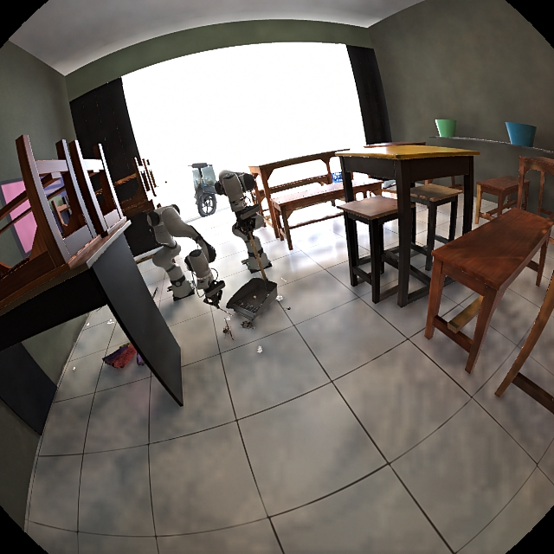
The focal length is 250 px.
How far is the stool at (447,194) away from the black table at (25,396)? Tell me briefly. Approximately 270.4 centimeters.
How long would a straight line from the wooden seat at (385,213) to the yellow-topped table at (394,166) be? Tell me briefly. It's about 21.6 centimeters.
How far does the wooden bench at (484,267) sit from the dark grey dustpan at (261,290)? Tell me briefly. That's roughly 120.7 centimeters.
